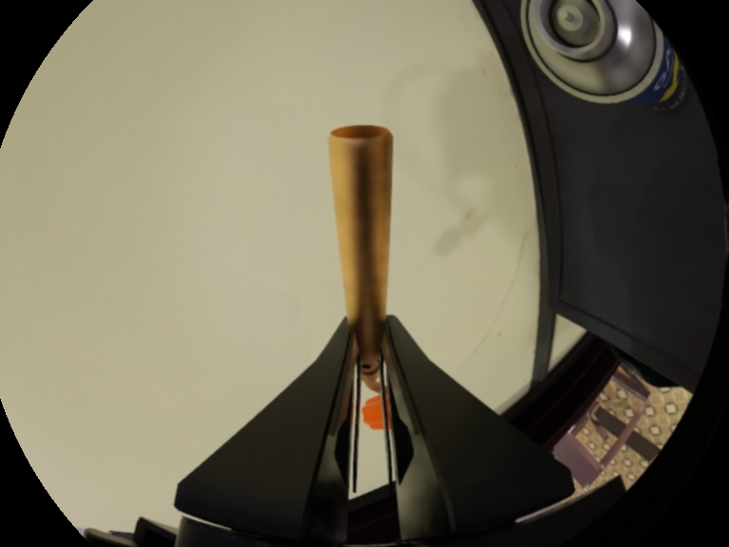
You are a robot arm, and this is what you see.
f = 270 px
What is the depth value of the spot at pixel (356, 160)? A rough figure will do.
approximately 4 centimeters

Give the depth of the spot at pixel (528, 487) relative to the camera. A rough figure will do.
approximately 2 centimeters

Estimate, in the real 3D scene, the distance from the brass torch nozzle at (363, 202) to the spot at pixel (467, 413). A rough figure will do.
approximately 4 centimeters

